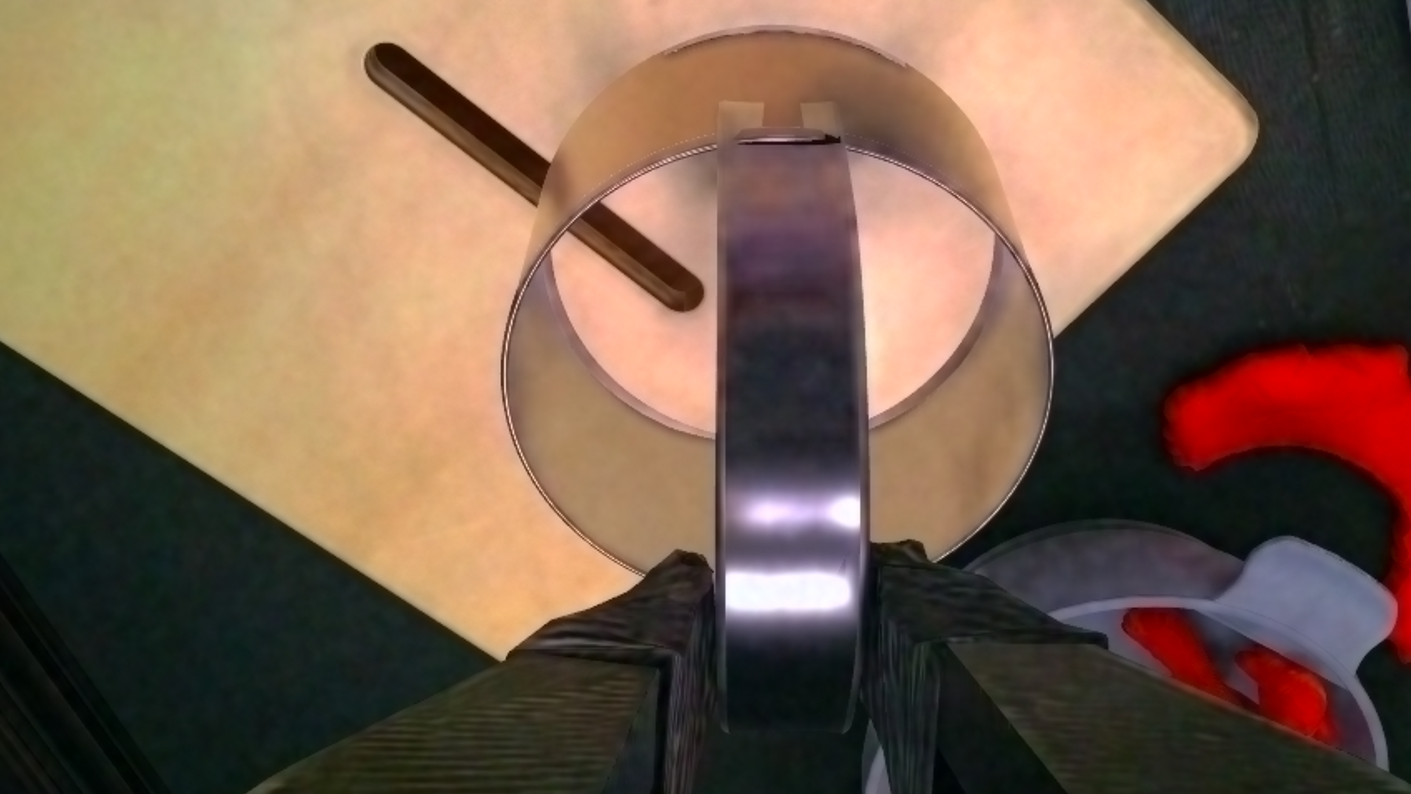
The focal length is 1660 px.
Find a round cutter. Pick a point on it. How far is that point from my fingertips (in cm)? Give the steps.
Where the fingertips would meet: at (786, 570), depth ≈ 15.0 cm
Round cutter: at (787, 608), depth ≈ 13.2 cm
Forward = object depth - fingertip depth = 13.2 - 15.0 = -1.8 cm
Right of the fingertips ≈ 0.0 cm
Down from the fingertips ≈ 0.2 cm
Total distance = √(forward² + right² + down²) = √((-1.8)² + 0.0² + 0.2²) = 1.8 cm
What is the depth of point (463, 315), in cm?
25.0
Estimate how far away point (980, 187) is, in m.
0.168
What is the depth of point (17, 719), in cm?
41.2
